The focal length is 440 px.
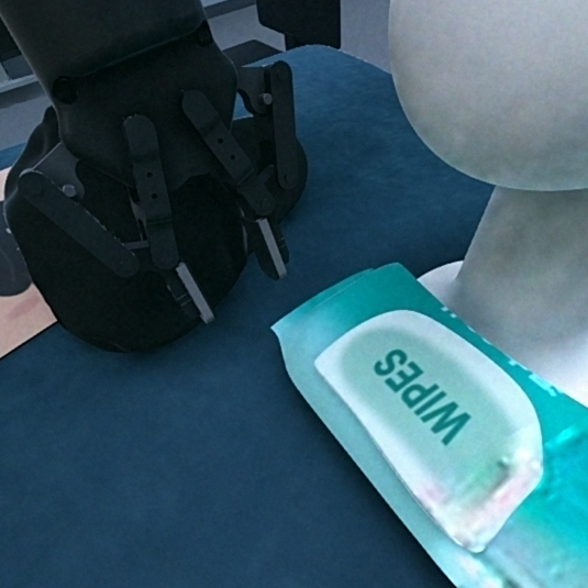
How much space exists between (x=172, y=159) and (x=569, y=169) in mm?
156

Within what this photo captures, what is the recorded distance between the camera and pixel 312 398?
9.33 inches

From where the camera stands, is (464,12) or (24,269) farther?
(24,269)

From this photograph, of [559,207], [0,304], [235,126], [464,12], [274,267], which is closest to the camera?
[464,12]

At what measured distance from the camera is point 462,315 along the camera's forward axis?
0.825ft

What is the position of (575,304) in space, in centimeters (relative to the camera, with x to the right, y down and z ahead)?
(13.6, 0.6, 21.2)

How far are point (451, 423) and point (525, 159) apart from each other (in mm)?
115

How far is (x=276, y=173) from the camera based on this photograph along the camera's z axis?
0.229 meters

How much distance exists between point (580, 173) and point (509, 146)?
2.5cm

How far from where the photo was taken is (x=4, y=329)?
0.334m

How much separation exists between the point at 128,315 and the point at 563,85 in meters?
0.258

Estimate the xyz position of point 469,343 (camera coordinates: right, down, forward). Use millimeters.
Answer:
(86, 25, 213)

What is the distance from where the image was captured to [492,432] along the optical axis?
18.4cm

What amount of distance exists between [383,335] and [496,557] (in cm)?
10.6

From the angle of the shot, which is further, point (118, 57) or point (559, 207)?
point (559, 207)

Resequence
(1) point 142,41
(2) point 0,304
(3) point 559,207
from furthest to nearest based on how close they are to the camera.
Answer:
(2) point 0,304 → (3) point 559,207 → (1) point 142,41

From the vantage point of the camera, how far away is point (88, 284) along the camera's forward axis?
29.1cm

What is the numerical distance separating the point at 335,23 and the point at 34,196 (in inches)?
49.18

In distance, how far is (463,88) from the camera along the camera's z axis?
12.3 cm

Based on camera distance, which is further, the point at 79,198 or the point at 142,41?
the point at 79,198

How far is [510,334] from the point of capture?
23.3 cm

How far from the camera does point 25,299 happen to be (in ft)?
1.163

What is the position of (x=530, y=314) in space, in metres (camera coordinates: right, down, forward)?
(0.119, 0.011, 0.221)
